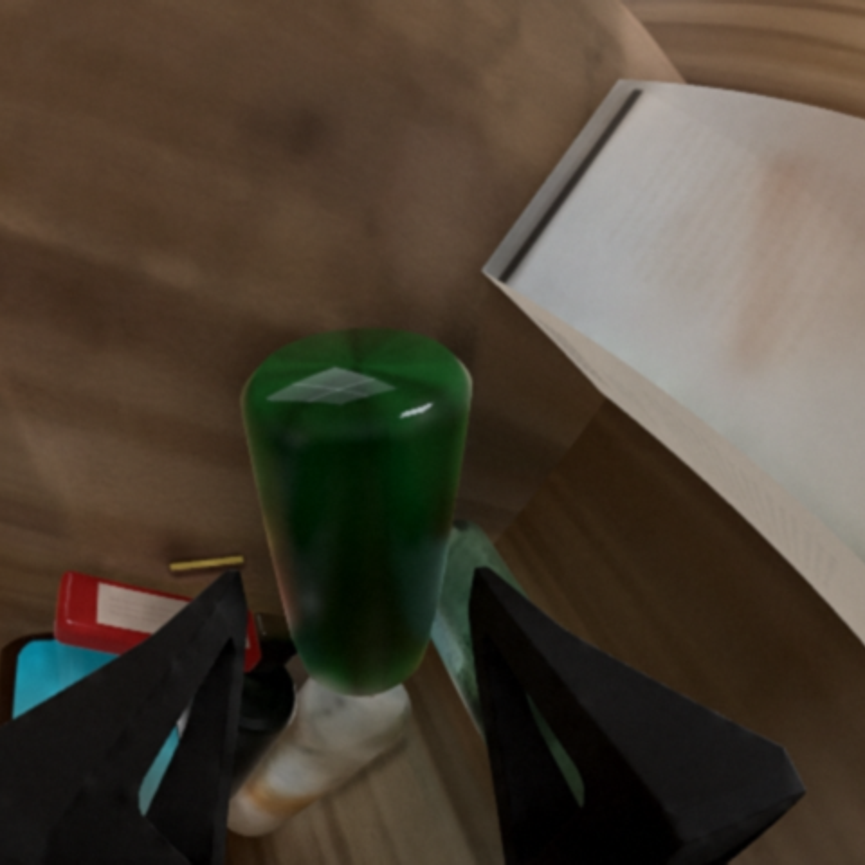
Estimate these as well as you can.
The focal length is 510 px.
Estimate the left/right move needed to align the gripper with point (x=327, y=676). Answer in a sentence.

The sideways correction needed to align the end effector with point (x=327, y=676) is 10 mm left.

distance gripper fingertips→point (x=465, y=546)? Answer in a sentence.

The gap between the jaw tips and point (x=465, y=546) is about 51 mm.

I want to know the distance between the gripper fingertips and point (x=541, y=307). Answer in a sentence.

Measured from the fingertips, point (x=541, y=307) is 71 mm away.

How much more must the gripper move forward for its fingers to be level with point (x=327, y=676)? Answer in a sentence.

The fingertips would come level with point (x=327, y=676) after a forward move of 12 mm.

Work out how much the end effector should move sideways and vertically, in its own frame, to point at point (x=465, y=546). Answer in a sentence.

To line the gripper up with point (x=465, y=546) in its own frame, it should move 32 mm right and 18 mm down.

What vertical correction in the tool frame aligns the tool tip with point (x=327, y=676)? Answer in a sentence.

To bring the jaws onto point (x=327, y=676) vertically in the wrist view, the gripper should travel 49 mm down.

